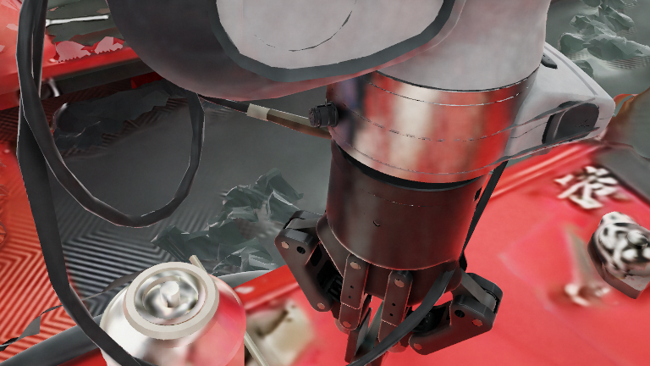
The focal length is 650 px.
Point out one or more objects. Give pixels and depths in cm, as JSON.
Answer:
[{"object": "off-white ring", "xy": [179, 329], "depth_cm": 27.1}]

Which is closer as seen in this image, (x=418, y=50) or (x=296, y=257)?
(x=418, y=50)

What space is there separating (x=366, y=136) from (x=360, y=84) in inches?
0.90

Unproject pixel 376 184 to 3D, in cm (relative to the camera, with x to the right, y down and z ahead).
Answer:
(2.2, 0.1, 28.4)

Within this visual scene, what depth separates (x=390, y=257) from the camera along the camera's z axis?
1.016 ft

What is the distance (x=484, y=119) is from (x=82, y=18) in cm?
136.1

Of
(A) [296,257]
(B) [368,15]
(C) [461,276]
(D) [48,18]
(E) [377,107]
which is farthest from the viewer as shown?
(D) [48,18]

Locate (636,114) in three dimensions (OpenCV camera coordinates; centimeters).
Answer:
(31.0, -6.8, 64.8)

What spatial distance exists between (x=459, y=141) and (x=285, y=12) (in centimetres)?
10.8

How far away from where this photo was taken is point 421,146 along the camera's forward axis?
0.847 ft

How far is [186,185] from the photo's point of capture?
259mm

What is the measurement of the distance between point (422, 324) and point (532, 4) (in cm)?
21.1

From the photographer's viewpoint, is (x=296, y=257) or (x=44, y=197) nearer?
(x=44, y=197)

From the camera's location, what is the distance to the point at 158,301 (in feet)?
0.938

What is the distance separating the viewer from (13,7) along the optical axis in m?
1.379

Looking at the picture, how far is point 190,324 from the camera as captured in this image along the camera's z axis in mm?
274

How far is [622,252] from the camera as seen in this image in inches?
20.75

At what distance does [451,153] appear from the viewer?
26.0cm
